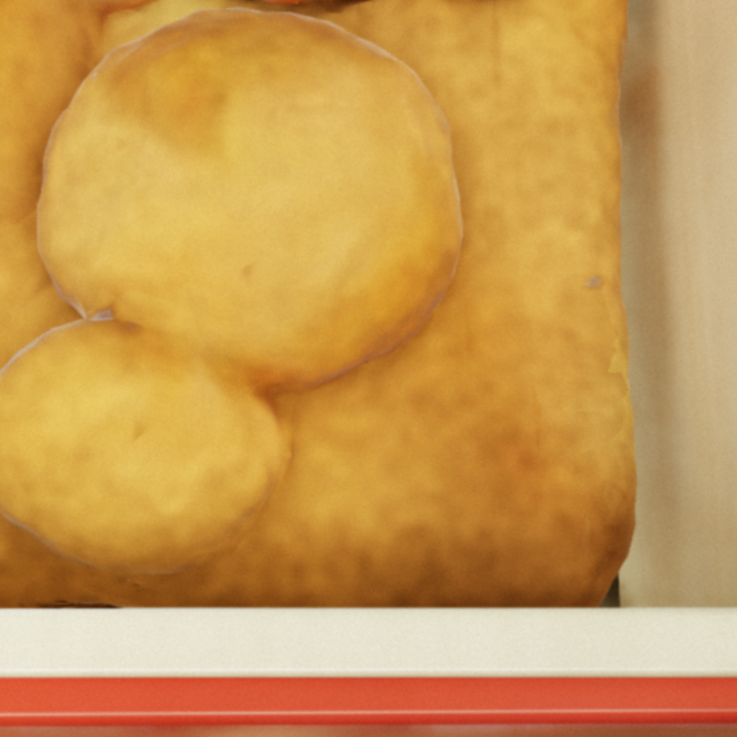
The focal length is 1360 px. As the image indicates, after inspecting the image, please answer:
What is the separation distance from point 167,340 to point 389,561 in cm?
3.7

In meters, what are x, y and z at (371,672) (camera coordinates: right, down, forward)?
(0.000, 0.027, 0.119)

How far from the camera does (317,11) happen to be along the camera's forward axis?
0.598 feet

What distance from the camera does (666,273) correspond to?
0.18 metres

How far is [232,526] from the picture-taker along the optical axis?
0.15m

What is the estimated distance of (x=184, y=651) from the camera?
0.12m

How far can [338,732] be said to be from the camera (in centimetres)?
13.0

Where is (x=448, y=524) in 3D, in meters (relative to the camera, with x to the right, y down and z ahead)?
(0.009, 0.018, 0.159)

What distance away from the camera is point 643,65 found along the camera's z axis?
20.0 cm

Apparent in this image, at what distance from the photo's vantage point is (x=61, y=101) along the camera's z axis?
6.68 inches

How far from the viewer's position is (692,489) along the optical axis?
16.9cm

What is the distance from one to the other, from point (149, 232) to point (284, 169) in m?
0.02

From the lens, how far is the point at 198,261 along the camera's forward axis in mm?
149

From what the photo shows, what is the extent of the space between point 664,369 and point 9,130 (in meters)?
0.09

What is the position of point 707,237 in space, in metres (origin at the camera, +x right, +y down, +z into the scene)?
(0.040, -0.015, 0.167)
